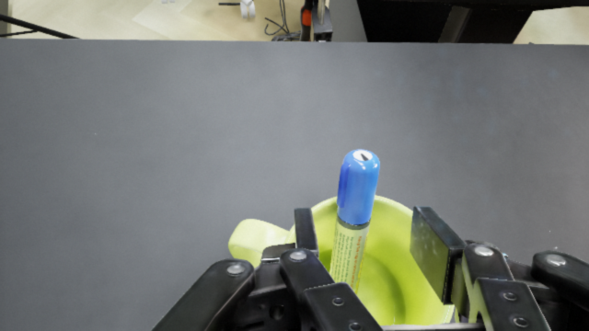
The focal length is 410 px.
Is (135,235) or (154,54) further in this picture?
(154,54)

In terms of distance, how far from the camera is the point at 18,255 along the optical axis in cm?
29.8

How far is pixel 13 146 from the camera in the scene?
1.127 ft

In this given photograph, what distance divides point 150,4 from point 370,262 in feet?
4.978

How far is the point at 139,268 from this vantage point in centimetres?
29.5

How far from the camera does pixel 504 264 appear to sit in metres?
0.118

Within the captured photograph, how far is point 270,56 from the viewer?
40.0 cm

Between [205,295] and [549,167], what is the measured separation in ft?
1.105

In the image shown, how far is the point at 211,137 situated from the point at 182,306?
26.2cm

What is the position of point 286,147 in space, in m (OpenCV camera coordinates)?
(-0.007, -0.015, 0.348)

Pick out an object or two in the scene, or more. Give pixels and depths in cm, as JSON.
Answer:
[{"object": "whiteboard marker", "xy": [345, 250], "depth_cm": 21.8}]

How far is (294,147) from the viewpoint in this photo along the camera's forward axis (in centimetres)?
34.8

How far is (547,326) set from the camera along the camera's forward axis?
8.6cm

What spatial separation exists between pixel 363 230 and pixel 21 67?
1.191 ft

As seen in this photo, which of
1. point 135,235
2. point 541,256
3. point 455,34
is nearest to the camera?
point 541,256

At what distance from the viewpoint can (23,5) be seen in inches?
59.17

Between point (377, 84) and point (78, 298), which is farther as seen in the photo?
point (377, 84)

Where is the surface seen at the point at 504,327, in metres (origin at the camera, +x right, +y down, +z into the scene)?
(0.044, 0.034, 0.086)
